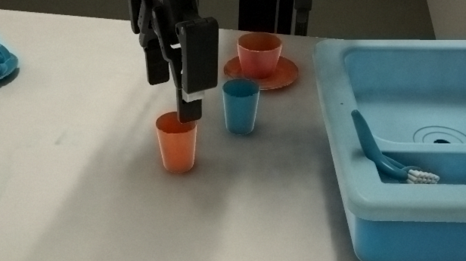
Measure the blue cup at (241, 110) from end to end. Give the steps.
Physical span ≈ 6.3 cm
Opposite edges: (241, 78), (241, 134)
Span in pixels = 134 - 78 = 56 px
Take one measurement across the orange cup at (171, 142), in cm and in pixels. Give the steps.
Physical span ≈ 3.6 cm
Opposite edges: (158, 142), (194, 142)
Span in pixels = 194 - 158 = 36 px
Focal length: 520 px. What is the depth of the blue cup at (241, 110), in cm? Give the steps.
Depth = focal length · physical span / span in pixels = 520 · 6.3 / 56 = 58.5 cm
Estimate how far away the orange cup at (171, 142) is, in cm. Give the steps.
Depth = focal length · physical span / span in pixels = 520 · 3.6 / 36 = 52.0 cm
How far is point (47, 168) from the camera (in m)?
0.548
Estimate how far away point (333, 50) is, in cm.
54.3
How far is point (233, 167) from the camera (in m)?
0.549
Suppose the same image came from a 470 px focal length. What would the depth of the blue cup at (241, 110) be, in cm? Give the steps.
Depth = focal length · physical span / span in pixels = 470 · 6.3 / 56 = 52.9 cm
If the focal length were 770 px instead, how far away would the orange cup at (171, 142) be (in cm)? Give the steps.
Depth = focal length · physical span / span in pixels = 770 · 3.6 / 36 = 77.0 cm
